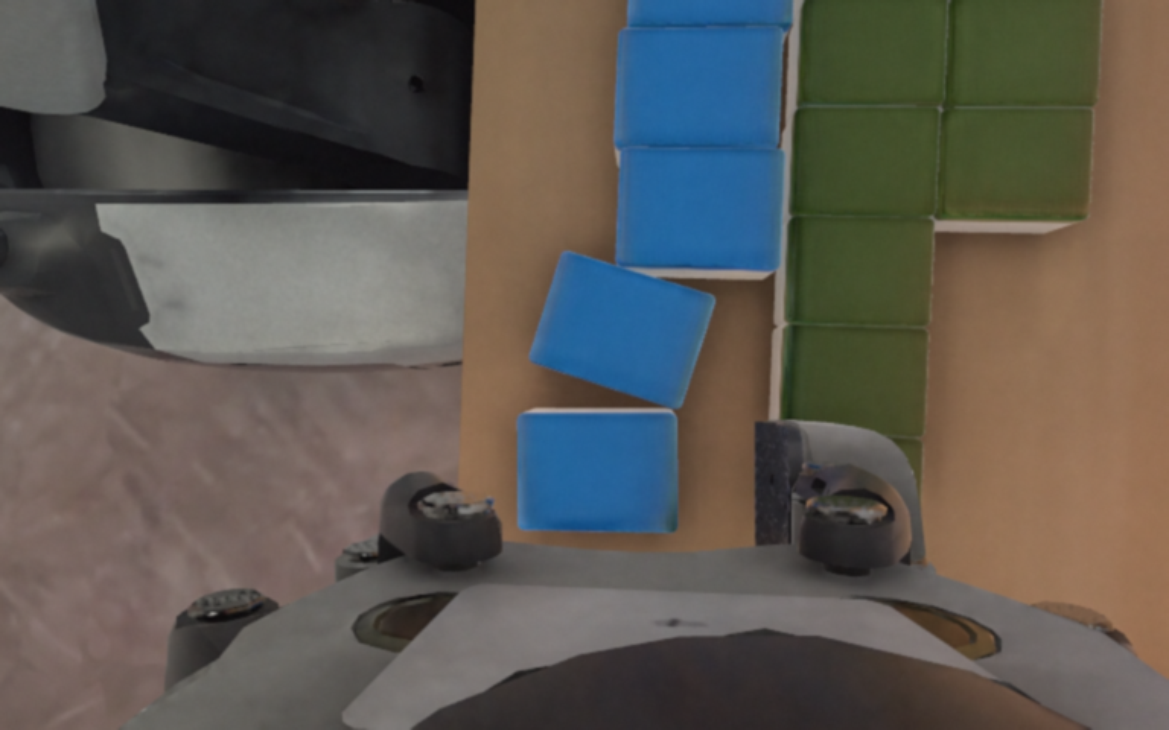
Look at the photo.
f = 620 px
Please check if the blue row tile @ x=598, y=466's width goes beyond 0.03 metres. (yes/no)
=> Yes.
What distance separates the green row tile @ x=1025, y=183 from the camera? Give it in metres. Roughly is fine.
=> The depth is 0.16 metres.
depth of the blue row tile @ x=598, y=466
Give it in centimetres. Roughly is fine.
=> The blue row tile @ x=598, y=466 sits about 16 centimetres away.
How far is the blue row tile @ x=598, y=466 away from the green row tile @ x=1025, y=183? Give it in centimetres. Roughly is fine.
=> About 13 centimetres, straight-line.
